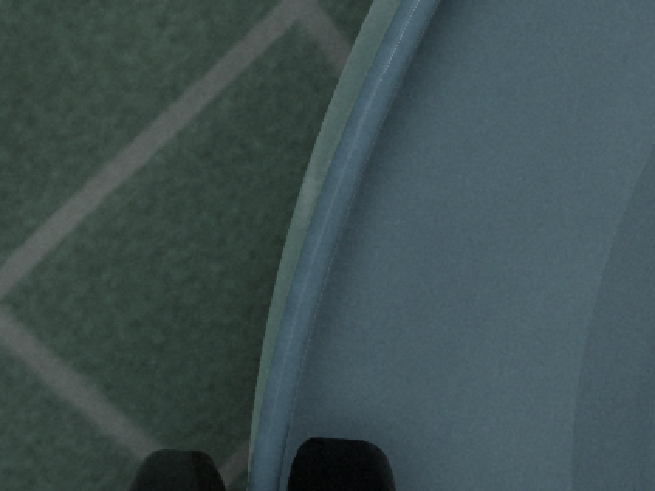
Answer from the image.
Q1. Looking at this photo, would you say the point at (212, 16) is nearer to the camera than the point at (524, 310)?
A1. No.

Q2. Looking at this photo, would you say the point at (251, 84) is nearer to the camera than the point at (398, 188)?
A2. No.

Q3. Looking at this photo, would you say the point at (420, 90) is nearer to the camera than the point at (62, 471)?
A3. Yes.

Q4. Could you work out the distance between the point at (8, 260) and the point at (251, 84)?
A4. That's roughly 32mm.

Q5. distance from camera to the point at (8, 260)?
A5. It's 178mm away.

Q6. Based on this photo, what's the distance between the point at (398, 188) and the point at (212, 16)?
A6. Close to 60mm.

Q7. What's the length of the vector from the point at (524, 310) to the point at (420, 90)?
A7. I'd say 22mm.

